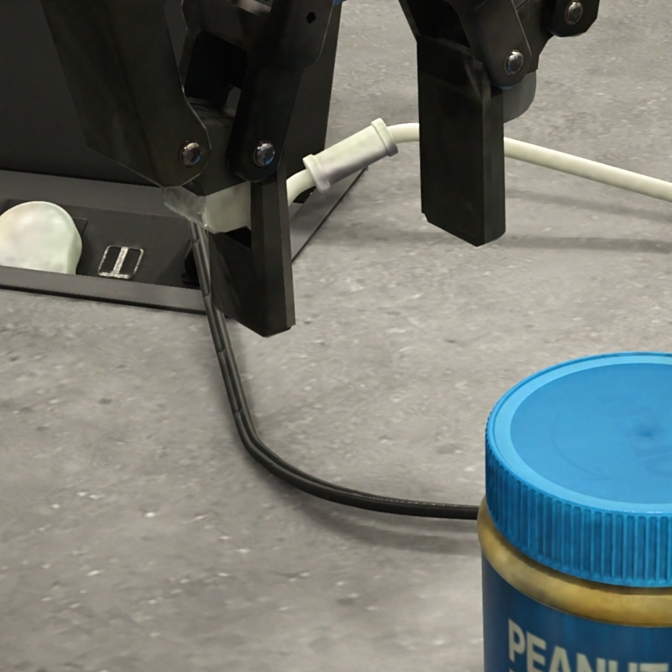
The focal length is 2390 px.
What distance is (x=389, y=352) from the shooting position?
0.827 m

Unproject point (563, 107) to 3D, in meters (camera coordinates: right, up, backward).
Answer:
(0.096, 0.096, -1.006)

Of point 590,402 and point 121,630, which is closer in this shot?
point 590,402

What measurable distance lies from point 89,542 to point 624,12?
47.3cm

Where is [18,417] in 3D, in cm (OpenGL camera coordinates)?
(-10.6, -2.7, -79.9)

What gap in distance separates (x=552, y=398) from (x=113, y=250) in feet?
1.352

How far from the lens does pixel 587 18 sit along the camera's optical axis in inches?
20.78

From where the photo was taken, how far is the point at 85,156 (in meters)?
0.986

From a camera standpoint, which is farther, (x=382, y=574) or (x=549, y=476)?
(x=382, y=574)

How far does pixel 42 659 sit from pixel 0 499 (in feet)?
0.291

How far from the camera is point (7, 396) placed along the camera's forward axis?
812mm

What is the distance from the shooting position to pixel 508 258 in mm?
886

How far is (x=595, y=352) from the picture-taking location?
821 millimetres

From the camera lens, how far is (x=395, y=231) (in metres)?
0.910

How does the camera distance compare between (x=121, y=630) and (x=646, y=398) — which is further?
(x=121, y=630)

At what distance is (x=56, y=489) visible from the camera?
758mm

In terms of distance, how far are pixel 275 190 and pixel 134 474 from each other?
287 millimetres
